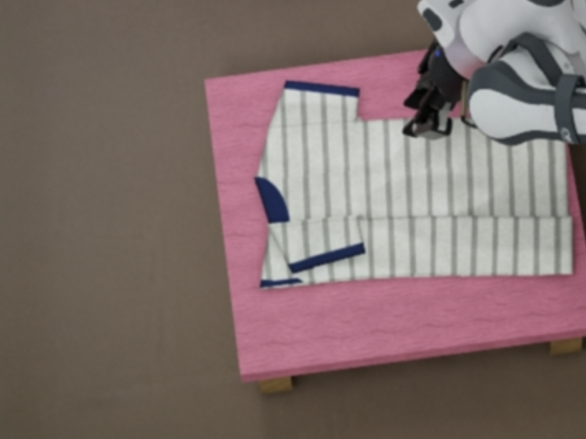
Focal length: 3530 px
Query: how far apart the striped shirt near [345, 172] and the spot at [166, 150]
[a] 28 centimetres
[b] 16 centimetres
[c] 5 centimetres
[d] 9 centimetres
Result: a
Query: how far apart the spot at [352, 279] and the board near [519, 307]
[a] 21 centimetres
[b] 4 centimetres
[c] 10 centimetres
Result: a
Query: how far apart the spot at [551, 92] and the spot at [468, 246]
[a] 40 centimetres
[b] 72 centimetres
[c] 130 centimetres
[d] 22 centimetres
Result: a
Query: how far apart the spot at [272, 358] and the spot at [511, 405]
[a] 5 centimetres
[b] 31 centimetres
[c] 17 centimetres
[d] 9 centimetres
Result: b
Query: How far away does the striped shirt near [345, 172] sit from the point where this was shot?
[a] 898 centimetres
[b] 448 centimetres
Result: b
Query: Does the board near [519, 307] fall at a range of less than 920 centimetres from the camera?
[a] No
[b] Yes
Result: b
